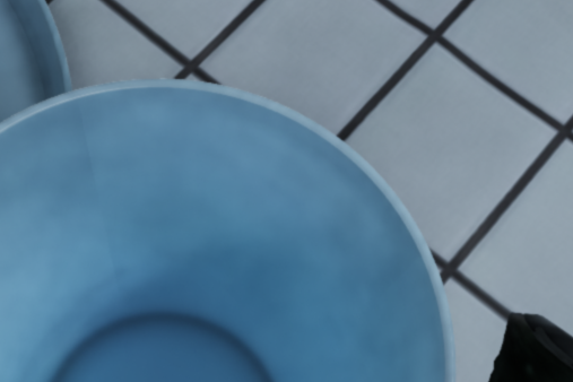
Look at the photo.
Is the blue cup located at x=219, y=341 rightward of where the gripper currently is? Reply YES or NO. -> YES
Need to align with the surface at x=453, y=120: what's my horizontal and vertical correction? Give it in mm. Number only. Use signs: + is left and up. -> [-68, 1]
The surface at x=324, y=24 closer than 240 millimeters to the fingertips? Reply YES or NO. -> YES
How far ahead along the tool axis is the blue cup located at x=219, y=341 from the TCP? Give it in mm. Number only. -> 54
Give the depth of the surface at x=453, y=120 relative to the camera. Give it in mm. Number only. -> 218
